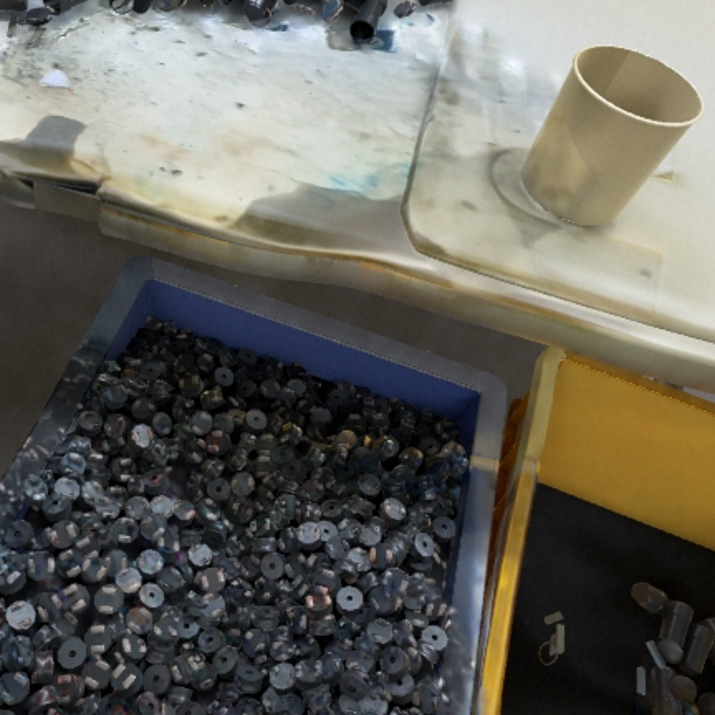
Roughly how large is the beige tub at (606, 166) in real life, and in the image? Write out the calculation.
Physical size: about 13.8 cm
Edges: (570, 221), (652, 58)
Size in pixels = sqrt((652 - 570)^2 + (221 - 58)^2) = 182 px
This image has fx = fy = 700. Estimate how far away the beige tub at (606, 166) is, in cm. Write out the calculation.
Depth = focal length * physical size / size in pixels = 700 * 13.8 / 182 = 53.1 cm
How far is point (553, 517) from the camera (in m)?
0.822
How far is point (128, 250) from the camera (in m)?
1.488
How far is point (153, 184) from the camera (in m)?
0.531
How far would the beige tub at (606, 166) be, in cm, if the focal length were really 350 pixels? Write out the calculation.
Depth = focal length * physical size / size in pixels = 350 * 13.8 / 182 = 26.5 cm
